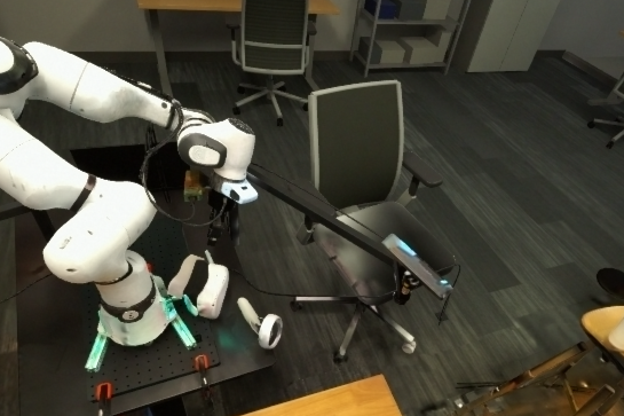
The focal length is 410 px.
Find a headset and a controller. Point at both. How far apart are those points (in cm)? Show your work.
Headset: at (204, 296), depth ≈ 111.0 cm
Controller: at (251, 316), depth ≈ 115.6 cm
Offset across the image ≈ 13.3 cm
Depth offset = 115.6 − 111.0 = 4.6 cm
Straight-line distance = √(offset across the image² + depth offset²) = √(13.3² + 4.6²) = 14.1 cm
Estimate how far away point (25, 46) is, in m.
0.789
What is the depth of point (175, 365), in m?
1.058
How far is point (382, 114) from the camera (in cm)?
168.0
